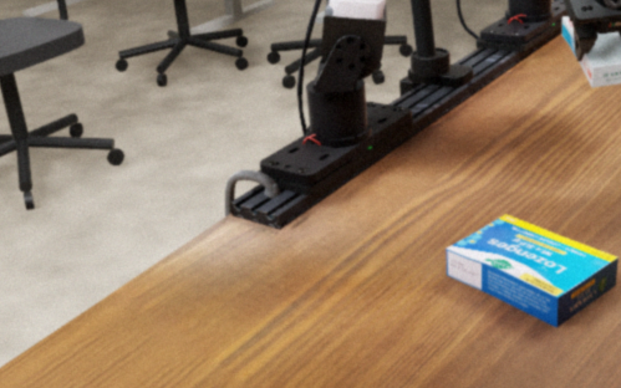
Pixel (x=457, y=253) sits 69.0 cm from the camera.
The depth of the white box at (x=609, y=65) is 89.4 cm.
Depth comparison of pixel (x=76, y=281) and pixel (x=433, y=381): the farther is pixel (x=76, y=281).
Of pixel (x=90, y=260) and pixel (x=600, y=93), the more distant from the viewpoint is pixel (x=90, y=260).
